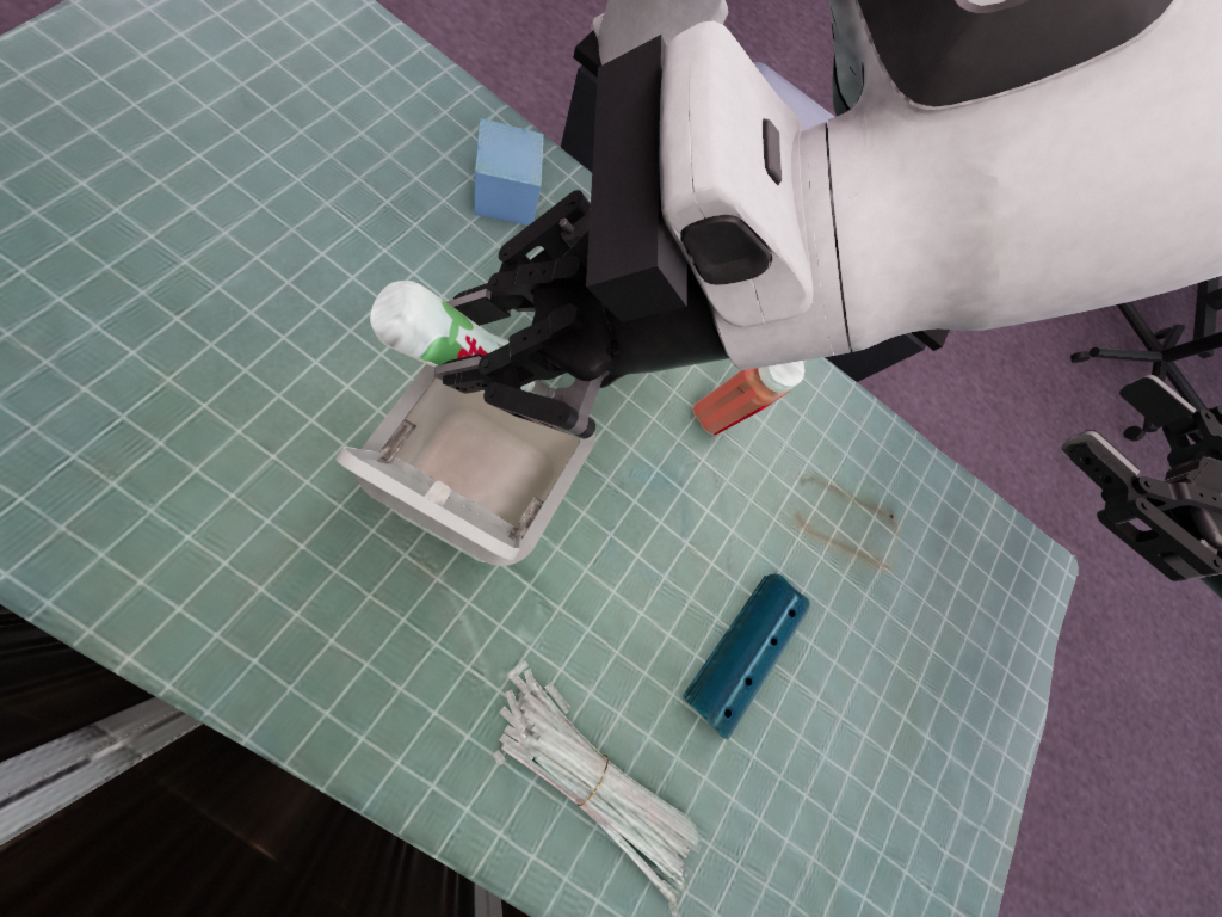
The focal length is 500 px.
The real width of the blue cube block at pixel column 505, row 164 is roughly 7 centimetres.
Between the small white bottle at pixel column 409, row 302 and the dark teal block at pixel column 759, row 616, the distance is 47 centimetres.
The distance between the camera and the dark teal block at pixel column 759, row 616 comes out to 55 centimetres.
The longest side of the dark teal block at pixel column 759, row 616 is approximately 17 centimetres.
